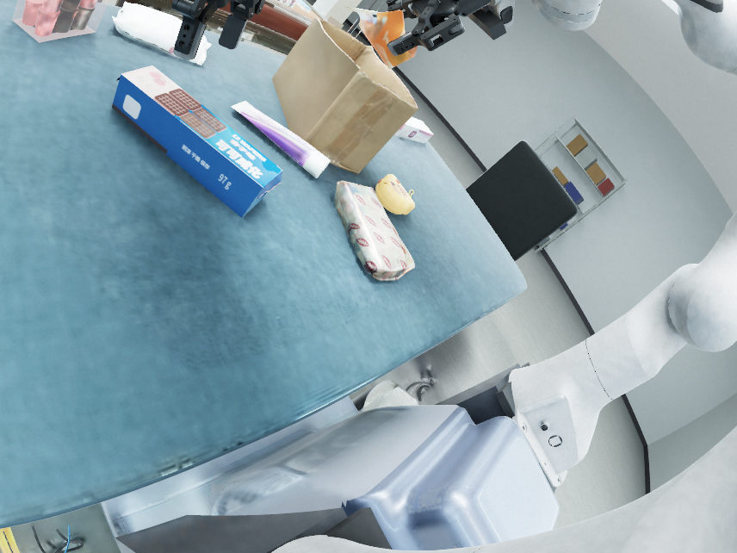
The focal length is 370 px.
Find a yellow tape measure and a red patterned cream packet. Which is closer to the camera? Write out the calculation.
Yellow tape measure: at (390, 201), depth ≈ 60.0 cm
Red patterned cream packet: at (374, 255), depth ≈ 45.7 cm
Compare the depths: 45.7 < 60.0
Closer: red patterned cream packet
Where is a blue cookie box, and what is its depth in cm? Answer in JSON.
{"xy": [229, 183], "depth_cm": 36.8}
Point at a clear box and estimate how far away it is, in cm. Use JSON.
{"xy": [42, 18], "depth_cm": 30.1}
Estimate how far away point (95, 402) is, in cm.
19.4
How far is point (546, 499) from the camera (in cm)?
37.3
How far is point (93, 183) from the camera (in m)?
0.28
